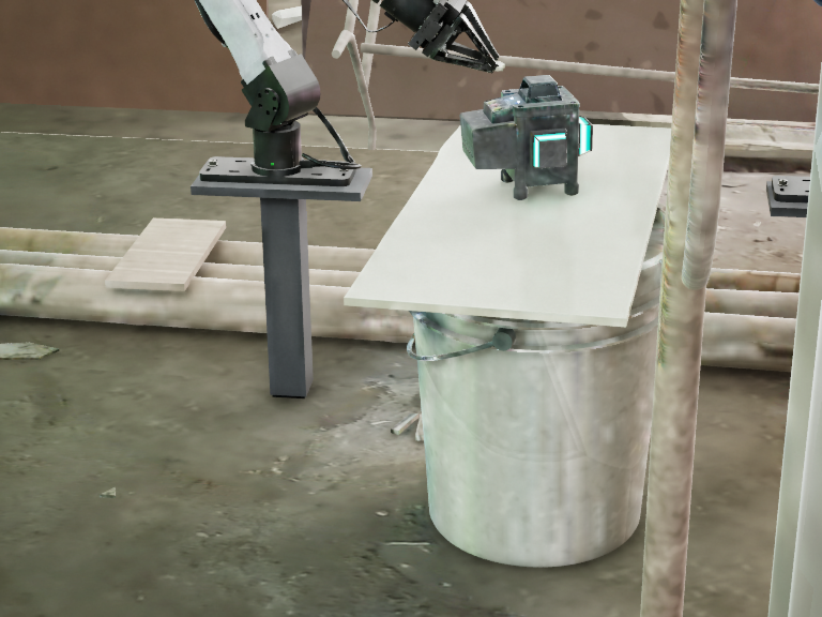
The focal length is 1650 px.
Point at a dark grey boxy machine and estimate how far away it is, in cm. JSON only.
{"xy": [548, 117], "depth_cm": 186.7}
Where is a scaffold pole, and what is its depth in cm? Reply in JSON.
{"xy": [674, 385], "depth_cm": 159.0}
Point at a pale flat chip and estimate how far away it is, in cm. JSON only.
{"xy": [24, 354], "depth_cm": 240.0}
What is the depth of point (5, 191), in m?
3.030
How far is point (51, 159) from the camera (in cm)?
318.8
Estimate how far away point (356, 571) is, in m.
1.886
